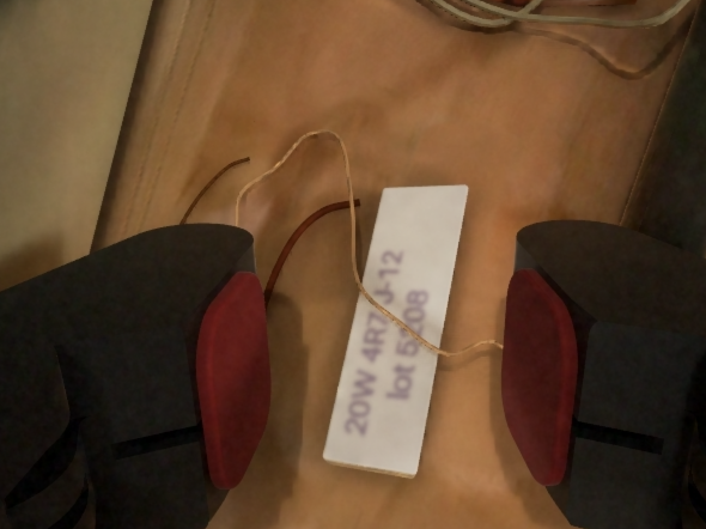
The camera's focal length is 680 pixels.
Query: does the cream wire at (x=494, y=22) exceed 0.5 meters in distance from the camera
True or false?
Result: False.
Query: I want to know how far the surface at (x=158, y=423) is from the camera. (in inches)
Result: ~4 inches.
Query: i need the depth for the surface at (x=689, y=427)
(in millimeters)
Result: ~95 millimeters.
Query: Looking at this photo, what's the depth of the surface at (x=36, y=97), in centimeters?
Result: ~16 centimeters.
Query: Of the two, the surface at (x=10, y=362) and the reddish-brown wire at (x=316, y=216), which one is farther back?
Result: The reddish-brown wire at (x=316, y=216).
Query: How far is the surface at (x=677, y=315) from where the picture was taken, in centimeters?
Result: ~10 centimeters.
